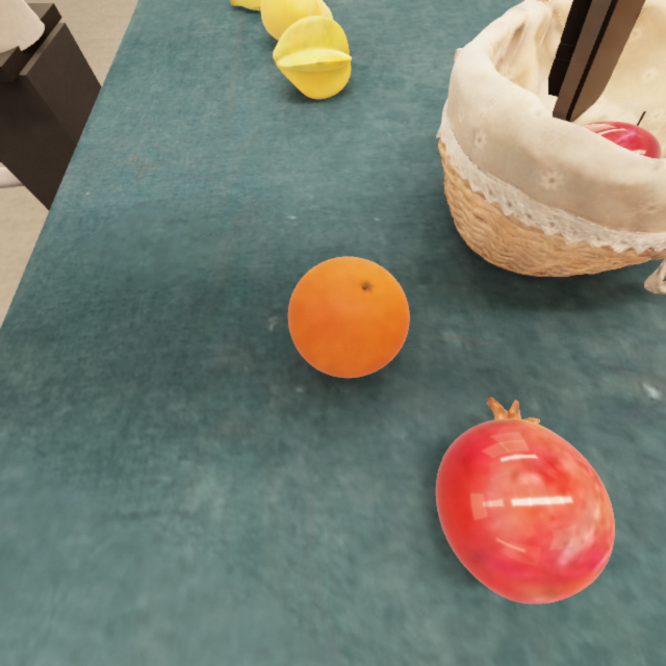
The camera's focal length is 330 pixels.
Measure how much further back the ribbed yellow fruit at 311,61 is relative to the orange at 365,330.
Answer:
16.4cm.
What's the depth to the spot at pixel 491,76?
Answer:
18.5cm.
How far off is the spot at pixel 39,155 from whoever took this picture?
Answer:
52.1cm.
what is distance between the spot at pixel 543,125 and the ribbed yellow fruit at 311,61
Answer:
28.3cm.
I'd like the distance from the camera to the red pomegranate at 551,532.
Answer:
13.1cm.
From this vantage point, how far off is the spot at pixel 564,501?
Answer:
13.5cm.
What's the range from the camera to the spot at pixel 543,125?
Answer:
16.6cm.
